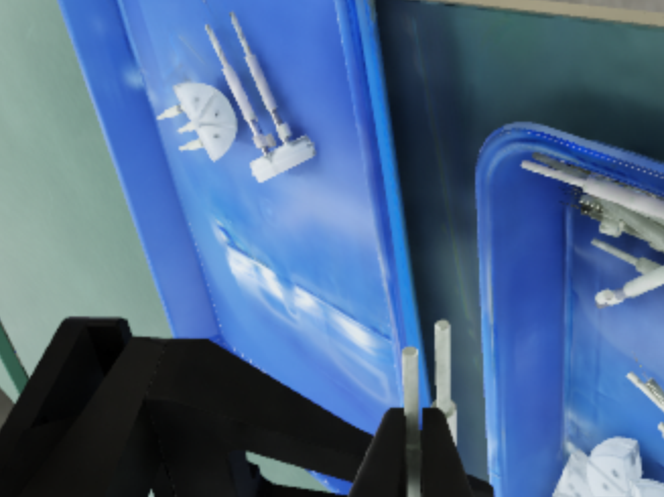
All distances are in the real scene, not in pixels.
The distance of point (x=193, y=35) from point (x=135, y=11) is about 58mm.
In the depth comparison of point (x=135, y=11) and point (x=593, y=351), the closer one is point (x=593, y=351).
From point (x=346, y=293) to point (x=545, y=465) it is 131mm.
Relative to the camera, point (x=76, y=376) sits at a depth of 190mm.
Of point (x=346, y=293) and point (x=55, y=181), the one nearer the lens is point (x=346, y=293).
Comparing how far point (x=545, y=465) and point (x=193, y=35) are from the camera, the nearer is point (x=545, y=465).
